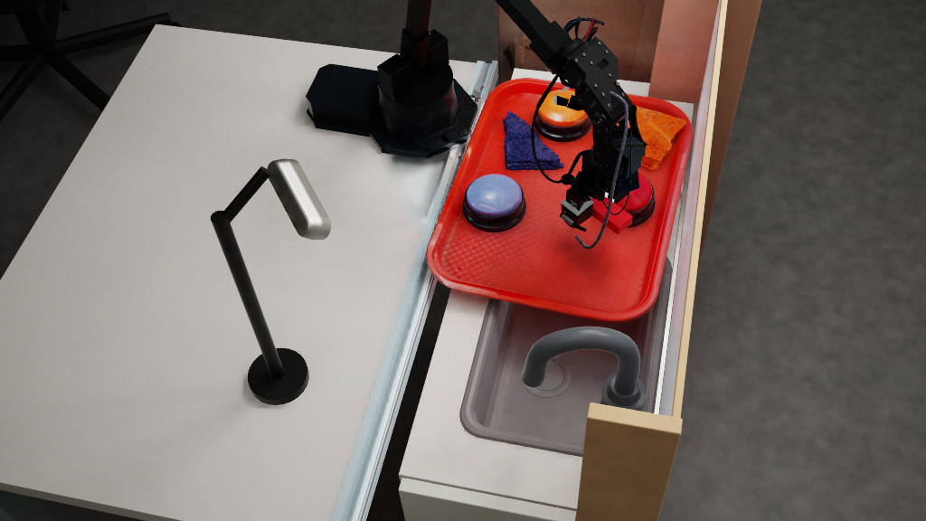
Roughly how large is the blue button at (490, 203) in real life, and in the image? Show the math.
Real span ~ 8.2 cm
Opposite edges: (463, 203), (526, 203)
Span in pixels = 526 - 463 = 63 px
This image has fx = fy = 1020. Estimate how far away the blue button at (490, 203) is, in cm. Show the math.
Distance = focal length * real span / span in pixels = 1020 * 8.2 / 63 = 132.8 cm
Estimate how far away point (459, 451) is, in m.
1.125
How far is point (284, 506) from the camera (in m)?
1.093
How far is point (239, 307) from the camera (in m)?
1.253
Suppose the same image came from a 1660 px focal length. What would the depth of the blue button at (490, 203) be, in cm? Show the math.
Distance = focal length * real span / span in pixels = 1660 * 8.2 / 63 = 216.1 cm
